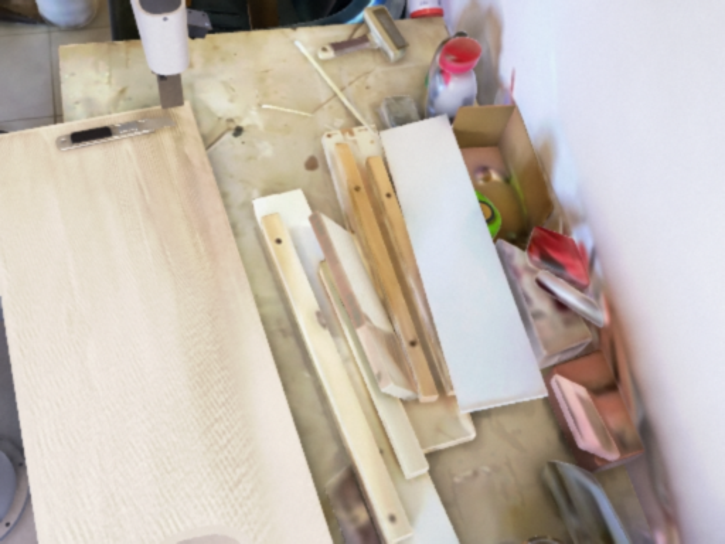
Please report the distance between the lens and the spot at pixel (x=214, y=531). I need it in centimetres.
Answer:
Looks like 30.1 centimeters.
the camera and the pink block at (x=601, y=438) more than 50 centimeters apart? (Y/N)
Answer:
Y
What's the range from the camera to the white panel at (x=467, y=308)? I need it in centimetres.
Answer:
87.2 centimeters or so.
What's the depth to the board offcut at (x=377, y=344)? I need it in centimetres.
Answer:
Close to 81.4 centimeters.
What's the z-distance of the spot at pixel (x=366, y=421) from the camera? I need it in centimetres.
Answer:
Close to 82.0 centimeters.
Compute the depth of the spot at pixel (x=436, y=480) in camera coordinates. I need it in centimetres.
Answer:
Estimated at 83.0 centimeters.
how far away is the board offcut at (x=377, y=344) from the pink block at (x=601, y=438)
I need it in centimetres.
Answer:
My estimate is 25.9 centimeters.
